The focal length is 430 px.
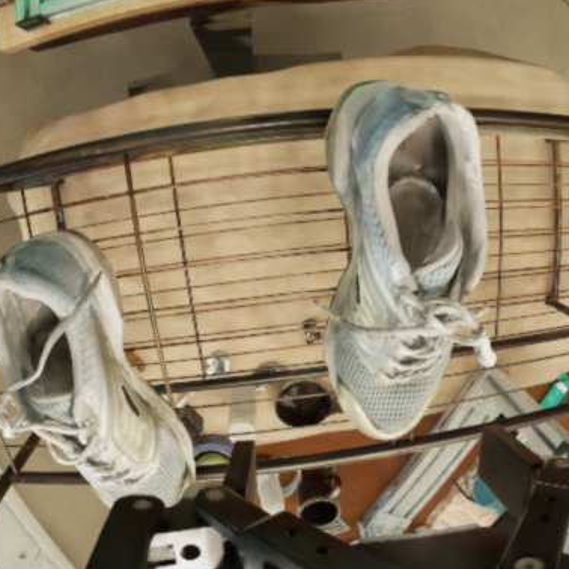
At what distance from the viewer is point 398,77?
578mm

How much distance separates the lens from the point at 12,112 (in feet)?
4.010

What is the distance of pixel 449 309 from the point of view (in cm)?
20.3

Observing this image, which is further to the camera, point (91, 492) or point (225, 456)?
point (91, 492)

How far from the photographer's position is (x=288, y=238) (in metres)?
0.631

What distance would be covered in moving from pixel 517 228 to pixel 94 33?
726 mm

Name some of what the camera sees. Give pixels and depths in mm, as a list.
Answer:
- shoe rack [262,128]: 288 mm
- sneaker [413,246]: 295 mm

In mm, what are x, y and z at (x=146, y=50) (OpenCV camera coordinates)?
(-433, -766, 1213)

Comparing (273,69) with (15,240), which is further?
(15,240)

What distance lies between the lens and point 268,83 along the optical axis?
0.570 meters

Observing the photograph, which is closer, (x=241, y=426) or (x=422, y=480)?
(x=241, y=426)

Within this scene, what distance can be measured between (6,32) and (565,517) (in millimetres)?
708

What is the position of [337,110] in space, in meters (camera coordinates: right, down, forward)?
(0.036, -0.115, 0.270)

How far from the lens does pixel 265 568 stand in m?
0.077

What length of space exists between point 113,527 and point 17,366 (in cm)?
20.8

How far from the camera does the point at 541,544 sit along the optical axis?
0.064 m

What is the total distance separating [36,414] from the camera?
9.23 inches

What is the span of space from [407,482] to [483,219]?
2.139 ft
